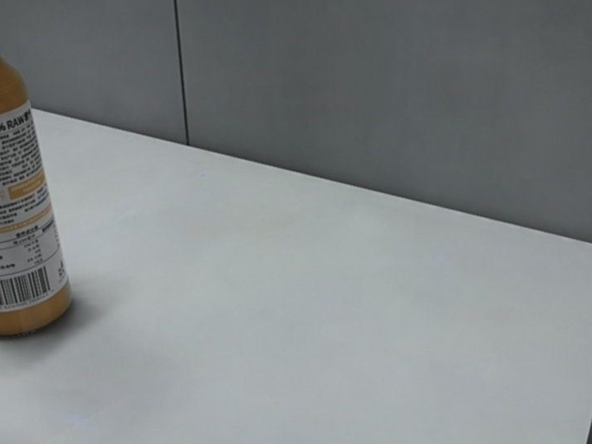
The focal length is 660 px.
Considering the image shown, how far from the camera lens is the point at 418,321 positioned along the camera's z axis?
0.36 meters

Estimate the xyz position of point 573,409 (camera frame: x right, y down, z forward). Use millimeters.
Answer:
(131, 88, 305)

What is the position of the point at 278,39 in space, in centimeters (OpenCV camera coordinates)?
(-1.3, -13.9, 50.0)

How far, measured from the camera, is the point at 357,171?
515mm

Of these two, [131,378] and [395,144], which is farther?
[395,144]

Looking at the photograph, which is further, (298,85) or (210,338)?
(298,85)

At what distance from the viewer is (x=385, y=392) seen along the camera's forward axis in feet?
1.04

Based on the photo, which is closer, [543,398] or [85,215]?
[543,398]

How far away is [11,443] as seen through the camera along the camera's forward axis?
0.966 feet

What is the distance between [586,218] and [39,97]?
53.1cm

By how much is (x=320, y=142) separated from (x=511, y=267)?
0.18m

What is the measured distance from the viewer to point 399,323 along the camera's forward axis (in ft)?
1.19

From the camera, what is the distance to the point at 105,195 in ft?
1.66

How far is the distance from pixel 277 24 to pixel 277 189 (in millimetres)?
125

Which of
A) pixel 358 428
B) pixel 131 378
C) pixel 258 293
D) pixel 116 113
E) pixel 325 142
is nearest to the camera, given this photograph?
pixel 358 428

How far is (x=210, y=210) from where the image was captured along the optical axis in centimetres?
48.4

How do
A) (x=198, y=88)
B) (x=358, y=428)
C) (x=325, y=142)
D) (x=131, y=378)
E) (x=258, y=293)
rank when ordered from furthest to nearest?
(x=198, y=88) → (x=325, y=142) → (x=258, y=293) → (x=131, y=378) → (x=358, y=428)

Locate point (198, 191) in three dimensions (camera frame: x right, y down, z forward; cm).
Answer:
(-7.5, -2.4, 51.1)

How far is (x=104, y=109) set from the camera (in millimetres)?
635

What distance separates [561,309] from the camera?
1.222 feet

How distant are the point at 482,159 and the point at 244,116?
20.2 centimetres

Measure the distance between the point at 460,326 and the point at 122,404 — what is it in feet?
0.60

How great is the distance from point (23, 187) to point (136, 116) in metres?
0.30
